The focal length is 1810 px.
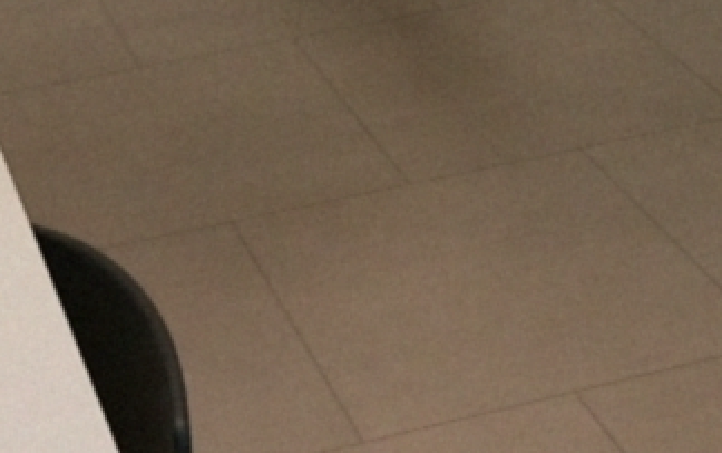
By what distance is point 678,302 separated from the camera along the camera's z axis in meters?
2.629

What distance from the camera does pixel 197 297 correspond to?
105.20 inches

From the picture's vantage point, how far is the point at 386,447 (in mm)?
2362

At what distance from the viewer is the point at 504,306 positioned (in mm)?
2631

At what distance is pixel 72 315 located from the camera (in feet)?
4.271

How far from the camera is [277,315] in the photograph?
2.627 metres

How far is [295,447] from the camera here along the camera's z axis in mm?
2366

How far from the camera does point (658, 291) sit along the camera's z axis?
8.709ft

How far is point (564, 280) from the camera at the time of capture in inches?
105.76
